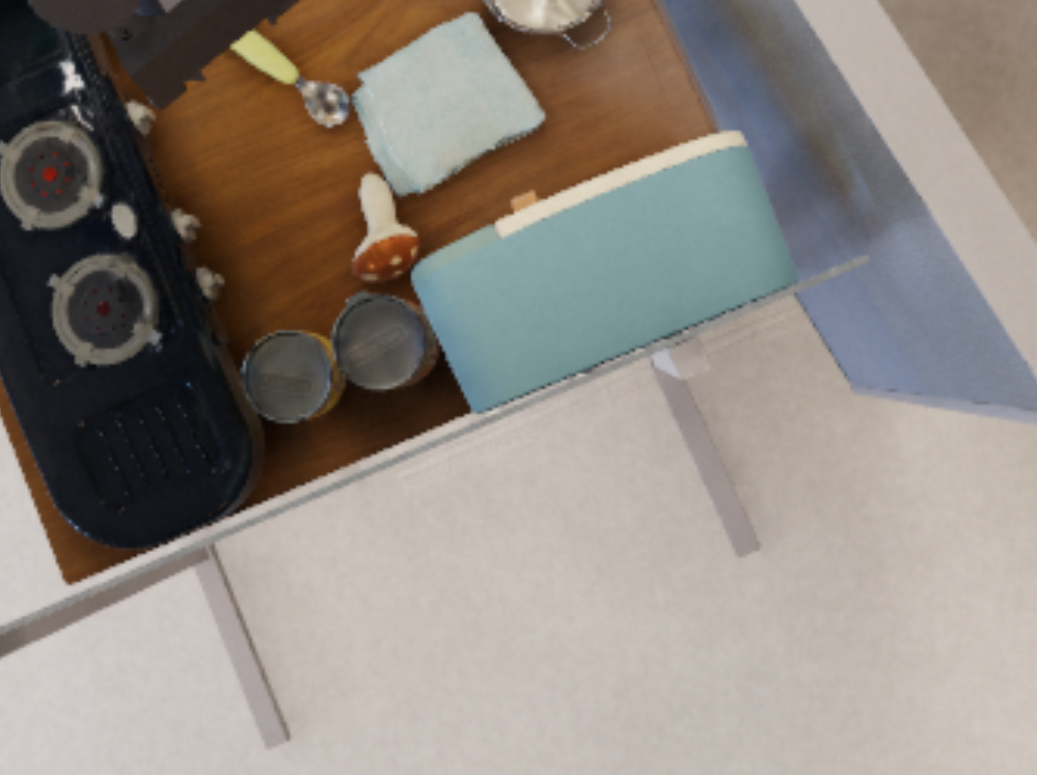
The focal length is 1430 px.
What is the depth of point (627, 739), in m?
1.67
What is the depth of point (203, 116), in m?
1.10
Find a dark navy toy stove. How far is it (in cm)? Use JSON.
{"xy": [129, 312], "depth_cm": 105.1}
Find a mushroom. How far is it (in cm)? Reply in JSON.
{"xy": [387, 244], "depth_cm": 102.0}
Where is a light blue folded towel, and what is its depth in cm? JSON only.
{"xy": [484, 107], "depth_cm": 105.3}
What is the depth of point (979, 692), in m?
1.61
